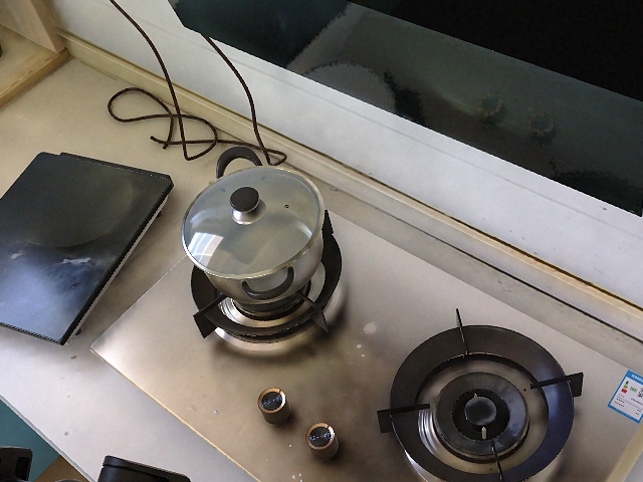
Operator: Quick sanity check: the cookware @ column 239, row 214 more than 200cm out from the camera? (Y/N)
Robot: N
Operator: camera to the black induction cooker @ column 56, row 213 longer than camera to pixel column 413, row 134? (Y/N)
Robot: Y
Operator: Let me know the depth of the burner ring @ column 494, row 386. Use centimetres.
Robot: ~112cm
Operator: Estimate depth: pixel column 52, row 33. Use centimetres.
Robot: ~179cm
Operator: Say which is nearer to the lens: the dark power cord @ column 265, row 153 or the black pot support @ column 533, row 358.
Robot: The black pot support
